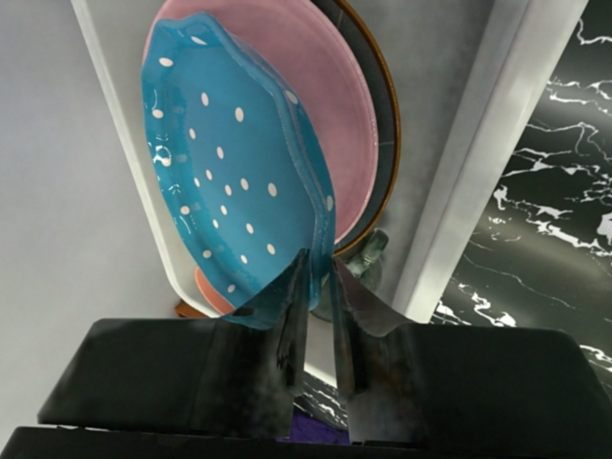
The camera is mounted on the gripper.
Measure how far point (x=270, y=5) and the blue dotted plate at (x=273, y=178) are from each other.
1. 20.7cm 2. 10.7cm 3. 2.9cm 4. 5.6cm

2

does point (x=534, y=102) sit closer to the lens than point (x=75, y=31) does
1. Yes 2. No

1

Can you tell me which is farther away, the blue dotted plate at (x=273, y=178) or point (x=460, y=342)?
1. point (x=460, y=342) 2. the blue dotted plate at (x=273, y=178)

2

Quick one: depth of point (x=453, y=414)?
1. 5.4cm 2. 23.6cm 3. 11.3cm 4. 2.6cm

4

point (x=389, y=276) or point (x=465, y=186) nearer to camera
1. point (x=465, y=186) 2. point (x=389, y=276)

1

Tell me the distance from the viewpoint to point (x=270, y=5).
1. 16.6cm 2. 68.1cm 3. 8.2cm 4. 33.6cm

1

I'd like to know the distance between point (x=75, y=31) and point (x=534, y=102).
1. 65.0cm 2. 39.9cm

2

